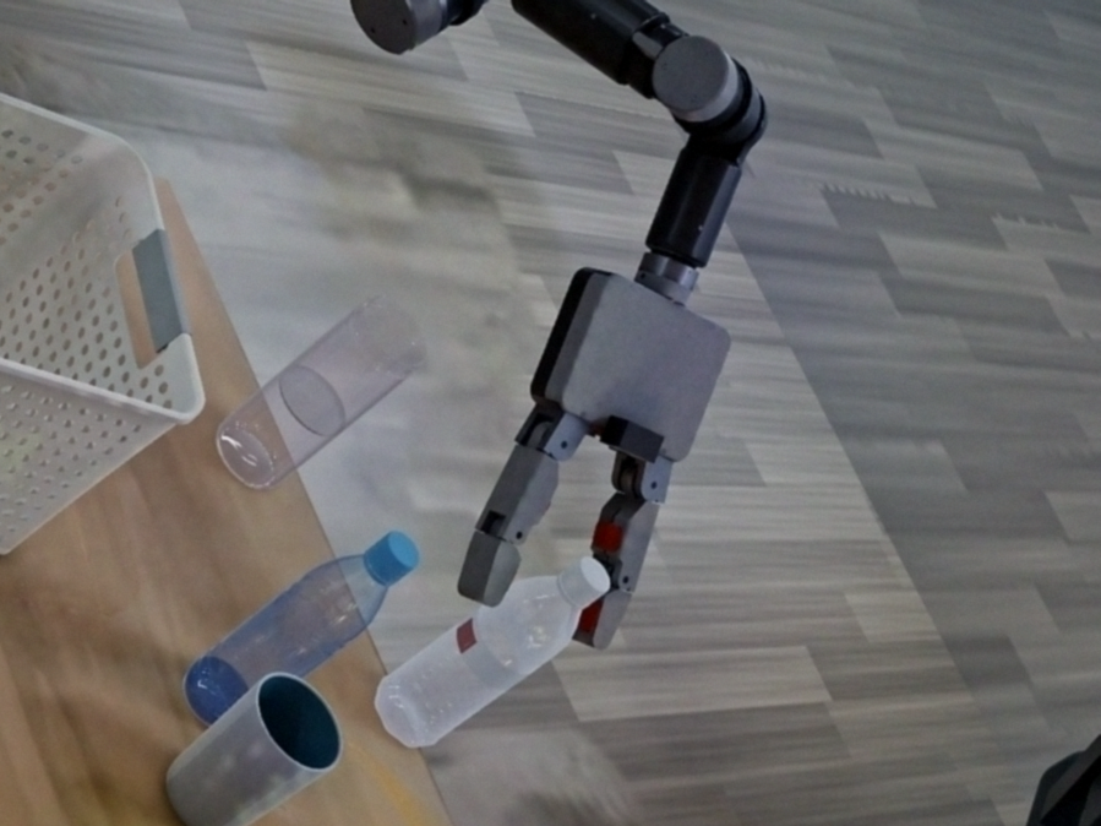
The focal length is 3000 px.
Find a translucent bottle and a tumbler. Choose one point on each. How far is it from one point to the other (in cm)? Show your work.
Translucent bottle: at (541, 612), depth: about 228.7 cm
Tumbler: at (241, 746), depth: about 210.4 cm
Offset in the image plane: about 23.1 cm
Depth offset = 228.7 - 210.4 = 18.3 cm
Distance = sqrt(offset in the image plane^2 + depth offset^2) = sqrt(23.1^2 + 18.3^2) = 29.5 cm
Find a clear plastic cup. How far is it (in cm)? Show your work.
Pixel: (372, 358)
Edge pixels: (229, 470), (412, 317)
Span in the image = sqrt((412 - 229)^2 + (470 - 317)^2) = 239 px
Actual span: about 19.4 cm
Depth = focal length * actual span / span in the image = 3000 * 19.4 / 239 = 243.5 cm
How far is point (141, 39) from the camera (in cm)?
409.0
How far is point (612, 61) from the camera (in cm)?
230.3
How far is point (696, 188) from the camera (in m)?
2.315
